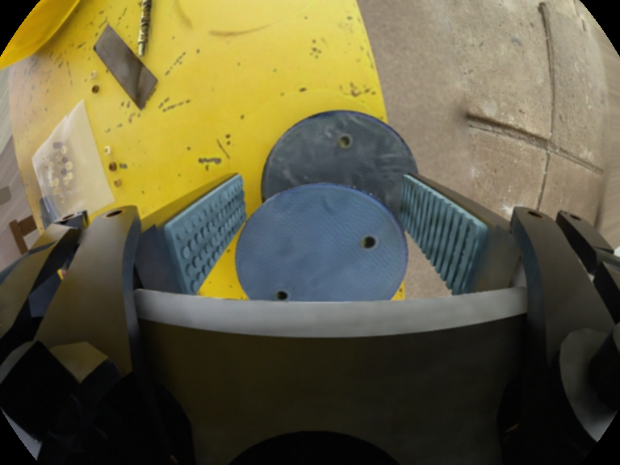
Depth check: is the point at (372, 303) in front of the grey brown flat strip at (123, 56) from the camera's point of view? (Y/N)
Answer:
Y
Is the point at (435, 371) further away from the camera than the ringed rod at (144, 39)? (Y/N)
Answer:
N
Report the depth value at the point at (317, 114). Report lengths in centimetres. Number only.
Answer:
11.2
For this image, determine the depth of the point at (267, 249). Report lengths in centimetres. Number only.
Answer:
11.4
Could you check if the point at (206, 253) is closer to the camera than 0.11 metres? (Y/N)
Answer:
Y
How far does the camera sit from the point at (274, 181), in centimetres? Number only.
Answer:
12.7
